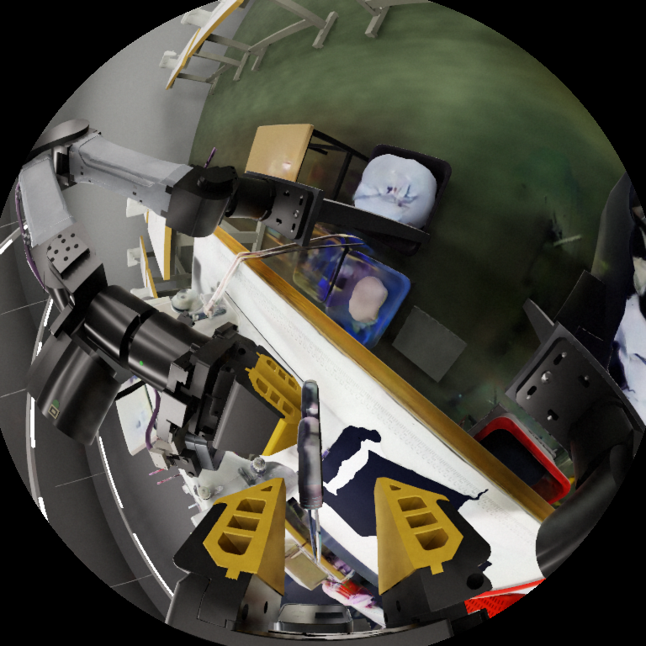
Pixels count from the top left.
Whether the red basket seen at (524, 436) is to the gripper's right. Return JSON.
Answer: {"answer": true}
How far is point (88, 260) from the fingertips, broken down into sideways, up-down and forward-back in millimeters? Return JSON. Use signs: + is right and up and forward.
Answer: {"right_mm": -181, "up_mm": 124, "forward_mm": 44}
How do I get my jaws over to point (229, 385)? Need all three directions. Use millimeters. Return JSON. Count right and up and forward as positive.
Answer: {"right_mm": -60, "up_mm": 36, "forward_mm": 41}
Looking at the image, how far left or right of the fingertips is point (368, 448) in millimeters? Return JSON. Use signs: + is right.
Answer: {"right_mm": 65}
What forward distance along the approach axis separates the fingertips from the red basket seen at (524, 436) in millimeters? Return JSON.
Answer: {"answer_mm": 144}
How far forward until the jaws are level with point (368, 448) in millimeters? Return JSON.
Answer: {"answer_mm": 178}
